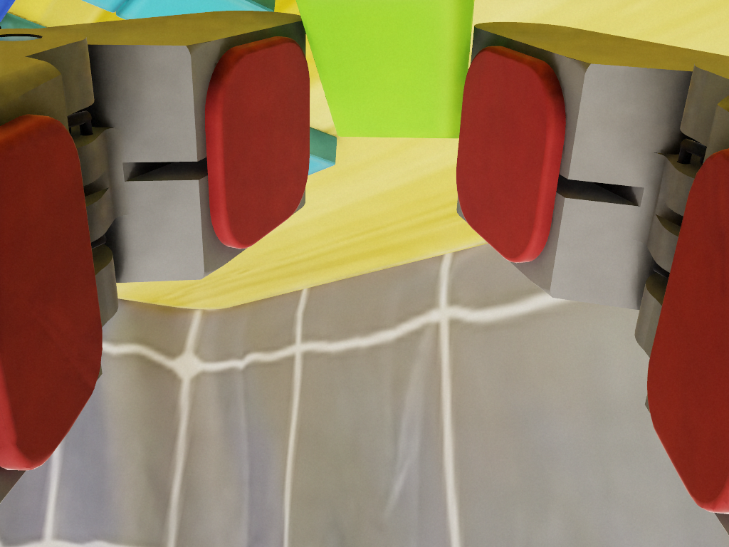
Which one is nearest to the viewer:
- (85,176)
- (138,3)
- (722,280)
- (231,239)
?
(722,280)

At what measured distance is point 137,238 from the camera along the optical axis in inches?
4.18

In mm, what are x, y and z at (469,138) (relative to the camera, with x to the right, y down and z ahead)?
(18, -23, 126)

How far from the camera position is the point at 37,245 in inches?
2.56

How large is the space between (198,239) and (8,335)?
0.159ft

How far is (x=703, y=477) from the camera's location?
0.216 ft

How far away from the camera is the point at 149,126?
10.0 cm

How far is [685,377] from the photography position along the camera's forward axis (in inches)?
2.78

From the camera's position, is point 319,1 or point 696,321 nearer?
point 696,321

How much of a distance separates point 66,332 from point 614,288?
2.92 inches

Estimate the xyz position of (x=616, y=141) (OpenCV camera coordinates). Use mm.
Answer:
(34, -18, 98)

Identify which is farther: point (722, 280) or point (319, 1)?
point (319, 1)

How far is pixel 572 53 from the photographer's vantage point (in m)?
0.102

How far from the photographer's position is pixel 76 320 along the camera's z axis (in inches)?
2.93

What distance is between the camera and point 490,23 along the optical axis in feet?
0.431

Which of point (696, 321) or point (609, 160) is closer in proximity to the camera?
point (696, 321)

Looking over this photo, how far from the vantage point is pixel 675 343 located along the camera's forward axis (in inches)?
2.88

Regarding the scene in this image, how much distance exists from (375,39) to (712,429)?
88mm

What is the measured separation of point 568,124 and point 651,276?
24 mm

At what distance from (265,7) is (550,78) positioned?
9.5 cm

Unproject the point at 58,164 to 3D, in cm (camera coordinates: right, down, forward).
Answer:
(-2.9, -1.0, 6.8)

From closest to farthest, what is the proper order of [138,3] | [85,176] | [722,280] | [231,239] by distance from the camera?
[722,280], [85,176], [231,239], [138,3]

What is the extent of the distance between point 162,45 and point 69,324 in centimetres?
4.2
